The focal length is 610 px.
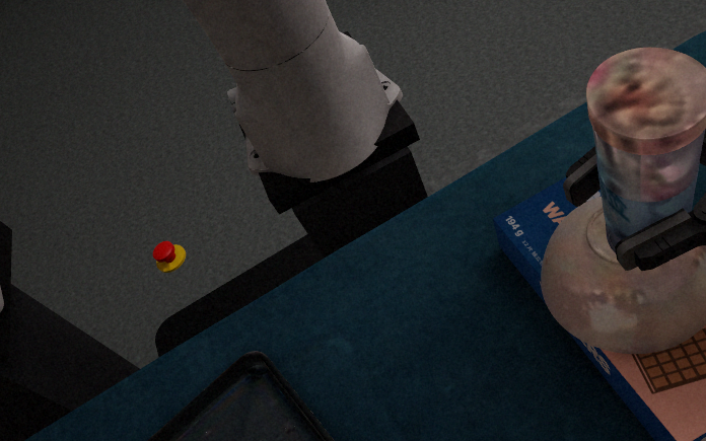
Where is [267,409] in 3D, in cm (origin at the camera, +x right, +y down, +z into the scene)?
(-7.3, 16.0, 51.7)

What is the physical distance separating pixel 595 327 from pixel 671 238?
4.65 inches

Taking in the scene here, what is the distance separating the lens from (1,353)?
65.1 cm

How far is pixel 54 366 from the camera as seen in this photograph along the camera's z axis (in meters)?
0.754

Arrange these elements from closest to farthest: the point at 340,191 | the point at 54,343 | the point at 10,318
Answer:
the point at 340,191 → the point at 10,318 → the point at 54,343

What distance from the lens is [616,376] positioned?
41.6cm

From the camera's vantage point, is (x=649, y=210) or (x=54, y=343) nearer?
(x=649, y=210)

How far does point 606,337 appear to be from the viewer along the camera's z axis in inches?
15.88

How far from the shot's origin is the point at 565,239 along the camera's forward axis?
0.414 meters

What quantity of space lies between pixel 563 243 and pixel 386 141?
10.40 inches

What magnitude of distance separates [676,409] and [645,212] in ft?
0.508

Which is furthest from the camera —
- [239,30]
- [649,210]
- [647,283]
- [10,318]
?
[10,318]

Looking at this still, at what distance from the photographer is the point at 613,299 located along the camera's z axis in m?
0.385

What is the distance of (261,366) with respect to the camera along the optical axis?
0.541 meters

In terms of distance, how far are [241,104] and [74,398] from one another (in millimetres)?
441

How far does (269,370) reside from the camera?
1.744 ft

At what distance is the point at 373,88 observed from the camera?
62.3cm

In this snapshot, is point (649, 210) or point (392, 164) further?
point (392, 164)

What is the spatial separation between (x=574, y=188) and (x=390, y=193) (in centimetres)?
34.7

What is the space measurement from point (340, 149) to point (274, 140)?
0.219 ft

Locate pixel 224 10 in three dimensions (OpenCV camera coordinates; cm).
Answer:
(-10.3, -16.8, 48.7)

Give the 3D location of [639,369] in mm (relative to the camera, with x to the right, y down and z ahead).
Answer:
(189, 98, 400)
